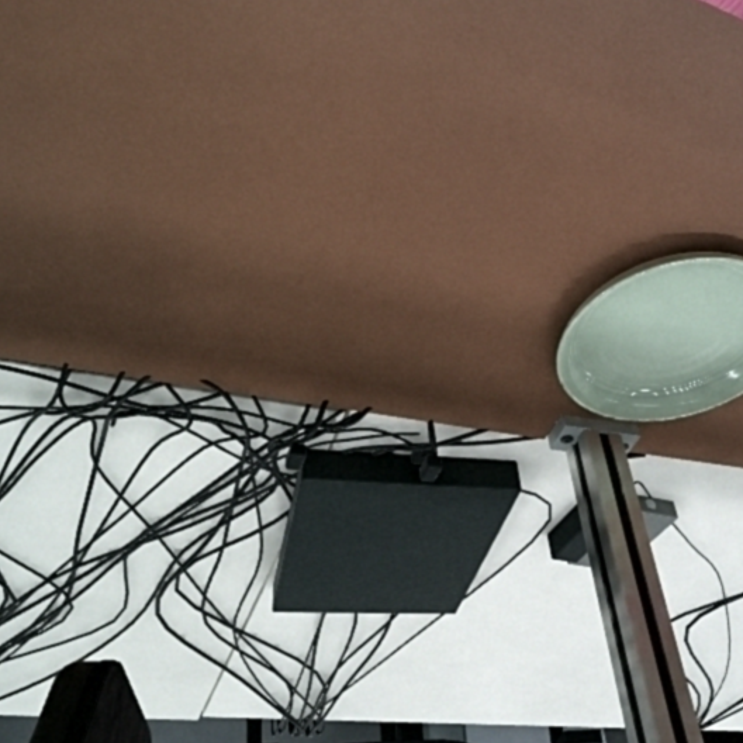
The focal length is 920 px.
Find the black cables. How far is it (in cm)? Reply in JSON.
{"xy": [315, 428], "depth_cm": 76.7}
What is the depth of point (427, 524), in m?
0.893
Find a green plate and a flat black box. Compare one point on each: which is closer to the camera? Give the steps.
Green plate: at (674, 329), depth ≈ 75.7 cm
Flat black box: at (382, 515), depth ≈ 87.2 cm
Depths: 75.7 < 87.2
Closer: green plate
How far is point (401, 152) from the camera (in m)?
0.600
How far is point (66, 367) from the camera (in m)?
0.711
